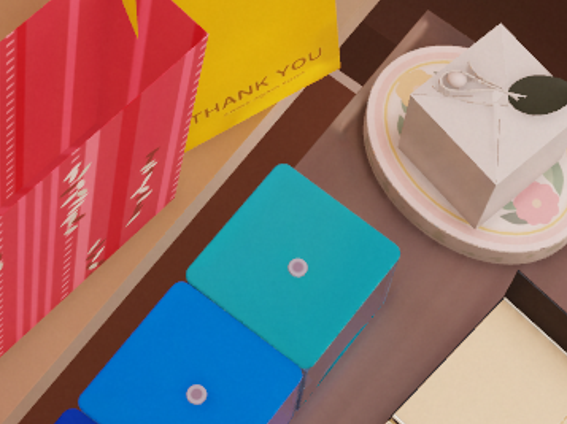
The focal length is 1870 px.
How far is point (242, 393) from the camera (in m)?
1.357
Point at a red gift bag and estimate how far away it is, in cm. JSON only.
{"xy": [77, 131], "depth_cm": 146.2}
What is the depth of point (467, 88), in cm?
146.5
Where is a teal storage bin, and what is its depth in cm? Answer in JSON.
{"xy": [272, 288], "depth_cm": 139.4}
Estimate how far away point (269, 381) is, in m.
1.362
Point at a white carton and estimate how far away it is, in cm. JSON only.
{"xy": [524, 108], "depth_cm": 145.9}
